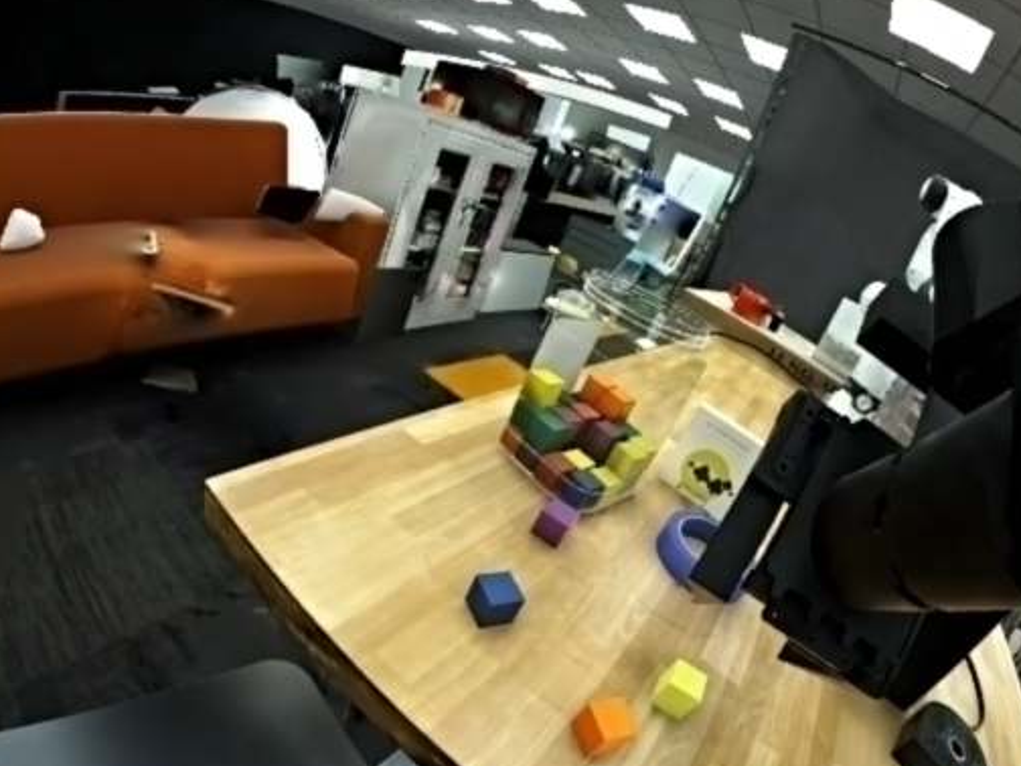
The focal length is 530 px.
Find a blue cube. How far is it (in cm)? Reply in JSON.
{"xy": [491, 598], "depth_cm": 31.0}
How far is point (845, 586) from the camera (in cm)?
15.7
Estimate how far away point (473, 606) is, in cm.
32.5
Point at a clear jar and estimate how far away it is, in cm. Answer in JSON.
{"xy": [604, 392], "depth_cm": 41.2}
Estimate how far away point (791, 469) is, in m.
0.204
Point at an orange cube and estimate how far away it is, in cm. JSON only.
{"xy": [602, 736], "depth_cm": 24.9}
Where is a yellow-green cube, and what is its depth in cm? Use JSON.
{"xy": [691, 685], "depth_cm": 29.8}
